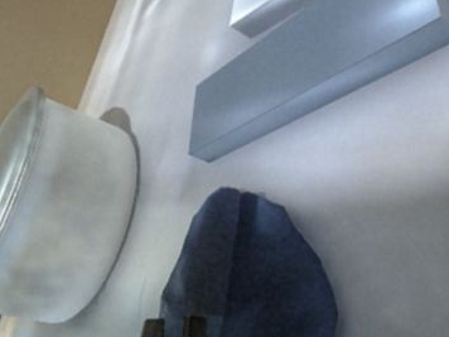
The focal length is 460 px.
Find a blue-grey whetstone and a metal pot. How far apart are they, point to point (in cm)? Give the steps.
Blue-grey whetstone: pixel (342, 47), depth: about 19.6 cm
Metal pot: pixel (33, 256), depth: about 29.6 cm
Offset across the image: about 21.0 cm
Depth offset = 29.6 - 19.6 = 10.0 cm
Total distance = sqrt(offset across the image^2 + depth offset^2) = sqrt(21.0^2 + 10.0^2) = 23.3 cm
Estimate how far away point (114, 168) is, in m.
0.34
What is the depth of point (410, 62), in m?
0.18
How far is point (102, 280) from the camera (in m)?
0.33
